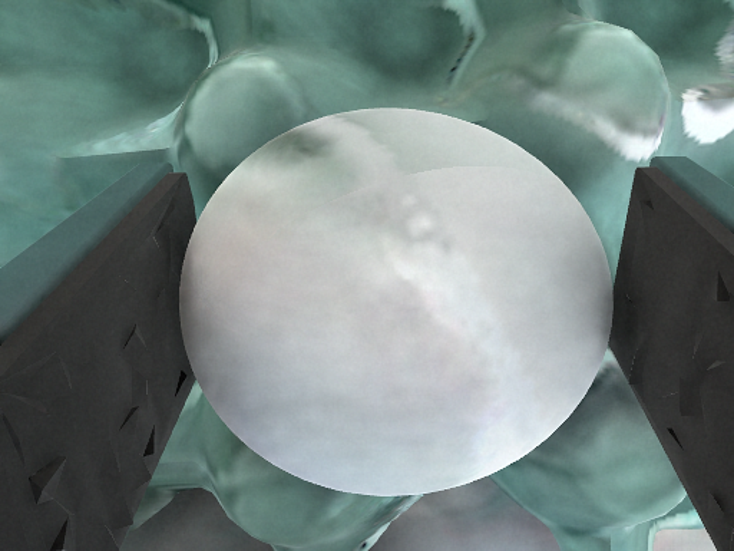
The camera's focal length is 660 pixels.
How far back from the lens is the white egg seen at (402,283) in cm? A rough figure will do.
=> 6
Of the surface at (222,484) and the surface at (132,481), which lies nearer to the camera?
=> surface at (132,481)
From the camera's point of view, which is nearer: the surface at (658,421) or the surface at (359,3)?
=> surface at (658,421)
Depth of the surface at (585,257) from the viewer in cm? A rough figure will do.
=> 7
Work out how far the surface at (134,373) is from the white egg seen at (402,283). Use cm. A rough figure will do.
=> 3
